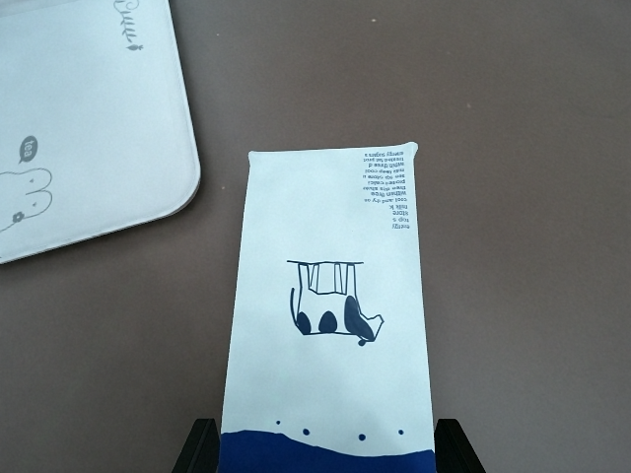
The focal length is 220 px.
### Guess how far point [150, 10] is from the lens.
1. 22.8cm 2. 36.2cm 3. 14.4cm
1. 22.8cm

### How far back from the lens is point [609, 229]?
1. 16.0cm 2. 135.6cm 3. 66.6cm 4. 32.7cm
1. 16.0cm

### Point [145, 20] closer than 42cm to the lens?
1. Yes 2. No
1. Yes

### Does point [261, 320] or point [488, 51] sit farther from the camera?
1. point [488, 51] 2. point [261, 320]
1. point [488, 51]

### Tell me the distance from the camera to point [114, 287].
1. 15.5cm 2. 22.1cm
1. 15.5cm

### How far off is point [564, 253] from whoever took this picture?
1. 29.8cm 2. 108.8cm 3. 15.6cm 4. 56.9cm
3. 15.6cm

